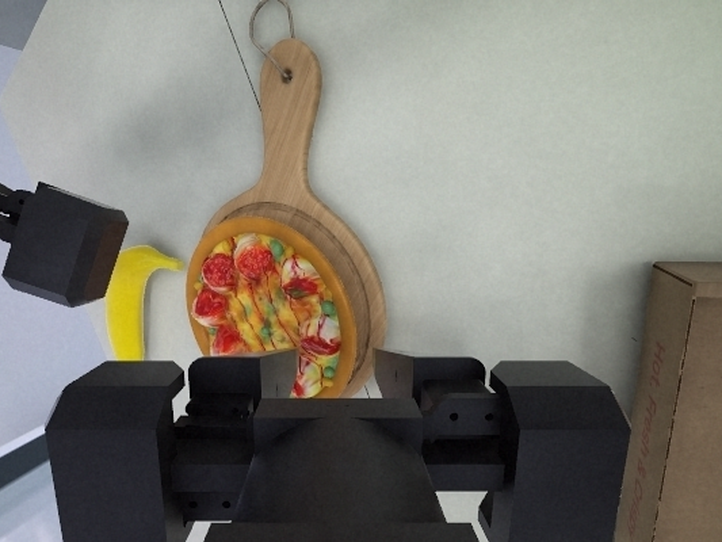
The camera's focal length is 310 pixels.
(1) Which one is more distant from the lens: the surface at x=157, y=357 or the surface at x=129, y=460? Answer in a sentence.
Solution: Depth comparison of the surface at x=157, y=357 and the surface at x=129, y=460: the farther is the surface at x=157, y=357.
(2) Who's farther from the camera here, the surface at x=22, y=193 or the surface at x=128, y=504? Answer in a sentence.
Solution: Checking the surface at x=22, y=193 against the surface at x=128, y=504, the farther from the camera turns out to be the surface at x=22, y=193.
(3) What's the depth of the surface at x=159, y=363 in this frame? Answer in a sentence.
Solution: The surface at x=159, y=363 sits 4.3 in from the camera.
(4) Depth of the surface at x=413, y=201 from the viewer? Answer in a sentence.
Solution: In camera coordinates, the surface at x=413, y=201 has a depth of 8.0 in.
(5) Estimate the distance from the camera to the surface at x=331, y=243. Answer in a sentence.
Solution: The surface at x=331, y=243 lies at roughly 8.7 in from the camera.
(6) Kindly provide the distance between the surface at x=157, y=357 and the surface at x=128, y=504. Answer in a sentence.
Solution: A straight line from the surface at x=157, y=357 to the surface at x=128, y=504 would be 12.6 in long.
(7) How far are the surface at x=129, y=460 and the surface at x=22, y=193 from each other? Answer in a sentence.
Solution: The segment joining the surface at x=129, y=460 and the surface at x=22, y=193 has a length of 6.9 in.
